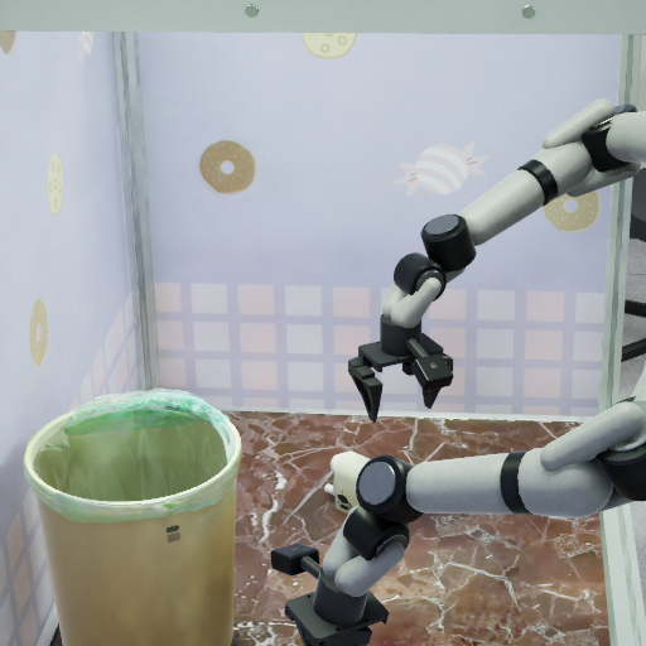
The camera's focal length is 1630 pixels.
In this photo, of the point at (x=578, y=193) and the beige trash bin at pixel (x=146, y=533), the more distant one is the point at (x=578, y=193).
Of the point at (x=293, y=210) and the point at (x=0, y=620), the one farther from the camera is the point at (x=293, y=210).
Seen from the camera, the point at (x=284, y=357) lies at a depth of 2.67 m.
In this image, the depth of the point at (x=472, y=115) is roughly 2.47 m.
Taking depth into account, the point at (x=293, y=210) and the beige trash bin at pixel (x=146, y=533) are 0.84 m apart.
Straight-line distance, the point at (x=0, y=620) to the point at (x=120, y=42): 0.92 m.
